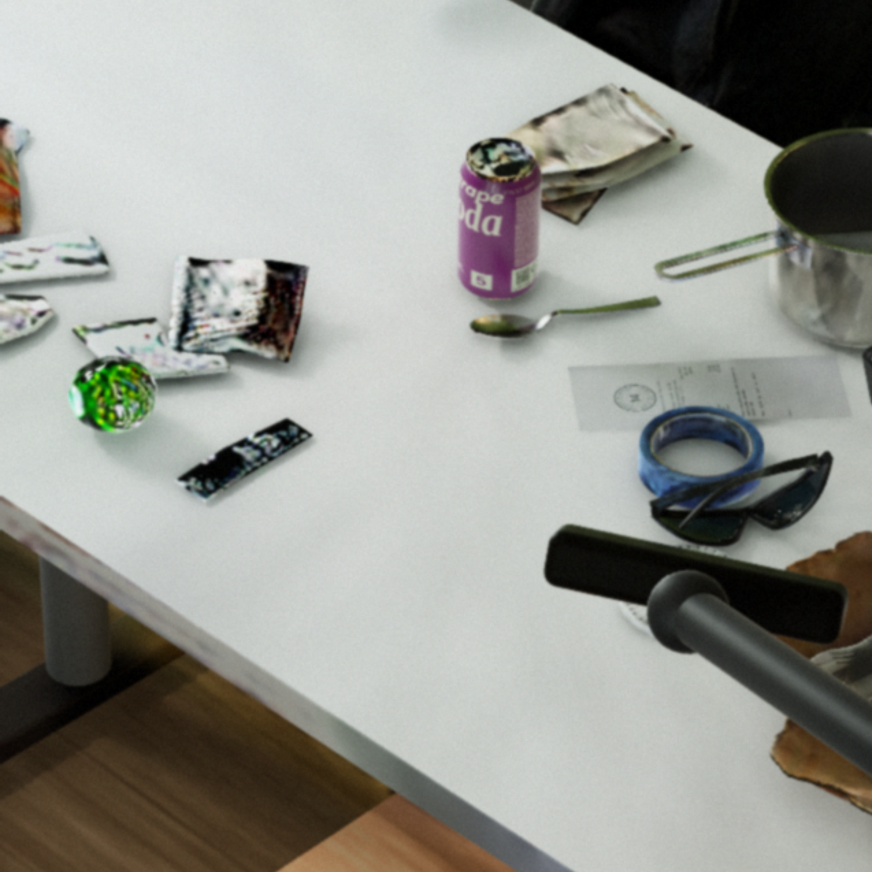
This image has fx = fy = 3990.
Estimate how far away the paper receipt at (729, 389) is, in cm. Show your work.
Real size: about 21.5 cm
Edges: (573, 398), (844, 384)
Apparent size = sqrt((844 - 573)^2 + (398 - 384)^2) = 271 px
Distance = focal length * real size / apparent size = 3990 * 21.5 / 271 = 316.5 cm
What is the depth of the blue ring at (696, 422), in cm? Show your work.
Real size: about 9.6 cm
Edges: (638, 461), (755, 428)
Apparent size = sqrt((755 - 638)^2 + (461 - 428)^2) = 122 px
Distance = focal length * real size / apparent size = 3990 * 9.6 / 122 = 314.0 cm
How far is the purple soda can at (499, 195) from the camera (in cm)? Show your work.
Real size: about 13.0 cm
Edges: (496, 299), (501, 138)
Apparent size = sqrt((501 - 496)^2 + (299 - 138)^2) = 161 px
Distance = focal length * real size / apparent size = 3990 * 13.0 / 161 = 322.2 cm
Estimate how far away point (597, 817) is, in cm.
275.9
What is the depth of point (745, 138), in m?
3.42
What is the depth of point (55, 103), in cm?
338.6
